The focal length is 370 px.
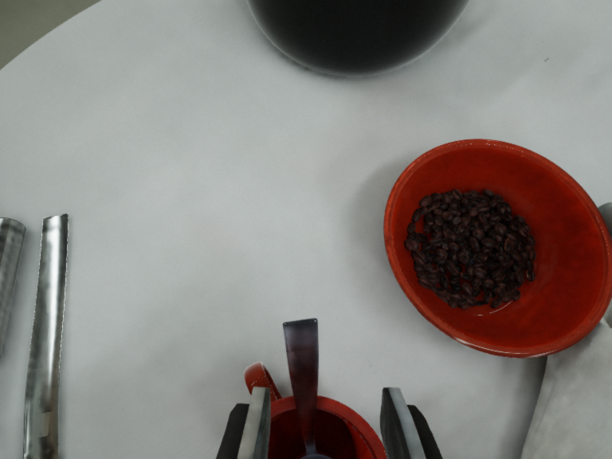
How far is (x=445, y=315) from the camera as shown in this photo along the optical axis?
282 millimetres

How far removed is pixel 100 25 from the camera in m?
0.40

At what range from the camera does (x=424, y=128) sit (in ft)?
1.19

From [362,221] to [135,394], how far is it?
0.732 feet

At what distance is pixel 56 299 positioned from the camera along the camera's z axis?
292 mm

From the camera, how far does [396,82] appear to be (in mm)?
381

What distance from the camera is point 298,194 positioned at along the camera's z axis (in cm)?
33.3

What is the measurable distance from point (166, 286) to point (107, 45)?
272 millimetres

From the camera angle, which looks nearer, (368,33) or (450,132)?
(368,33)

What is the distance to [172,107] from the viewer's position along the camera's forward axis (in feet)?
1.19

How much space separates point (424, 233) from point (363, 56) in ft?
0.56

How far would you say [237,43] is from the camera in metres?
0.39

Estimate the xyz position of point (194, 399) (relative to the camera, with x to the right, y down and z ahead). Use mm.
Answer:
(-82, 125, 272)

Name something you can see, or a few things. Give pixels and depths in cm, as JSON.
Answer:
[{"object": "red bowl", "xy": [578, 236], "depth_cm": 28.2}, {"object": "metal utensil", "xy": [297, 337], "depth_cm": 16.5}, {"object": "coffee beans", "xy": [499, 272], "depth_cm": 29.8}]

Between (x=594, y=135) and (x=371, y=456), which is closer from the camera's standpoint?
(x=371, y=456)

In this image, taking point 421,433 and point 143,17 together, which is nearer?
point 421,433

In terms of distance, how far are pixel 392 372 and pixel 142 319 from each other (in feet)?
0.65

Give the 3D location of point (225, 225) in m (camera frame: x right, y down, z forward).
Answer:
(-0.069, -0.004, 0.321)
